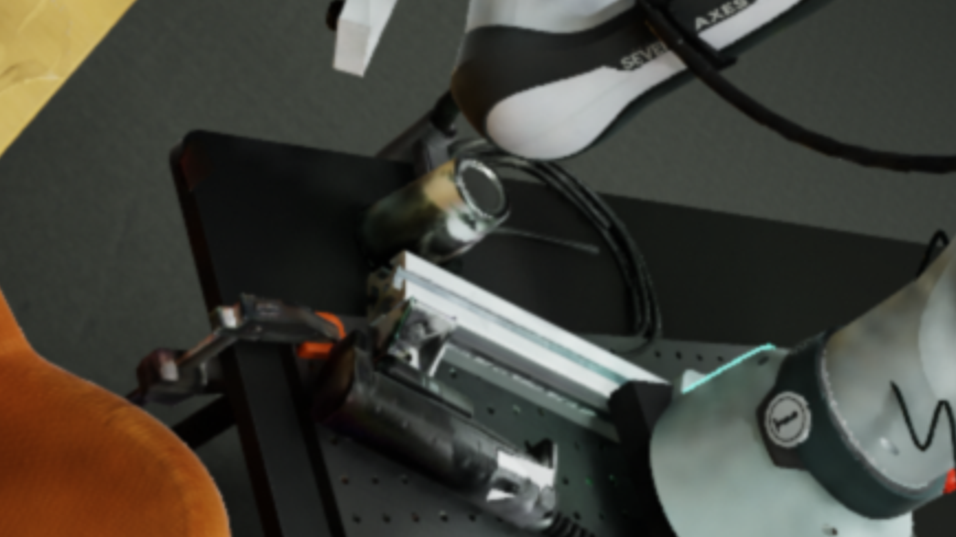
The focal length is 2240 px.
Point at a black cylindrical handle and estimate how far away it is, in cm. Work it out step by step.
Pixel: (382, 399)
Edge pixels: (321, 367), (559, 503)
Apparent size = √((559 - 321)² + (503 - 367)²) = 274 px
Physical size ≈ 17.8 cm
Distance from the camera = focal length · physical size / apparent size = 2240 · 17.8 / 274 = 145.5 cm
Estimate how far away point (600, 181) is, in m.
3.181
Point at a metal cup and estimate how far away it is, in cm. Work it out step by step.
Pixel: (450, 194)
Edge pixels: (363, 260), (504, 183)
Apparent size = √((504 - 363)² + (260 - 183)²) = 161 px
Physical size ≈ 10.9 cm
Distance from the camera = focal length · physical size / apparent size = 2240 · 10.9 / 161 = 151.7 cm
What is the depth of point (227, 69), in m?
2.766
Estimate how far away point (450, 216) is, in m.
1.489
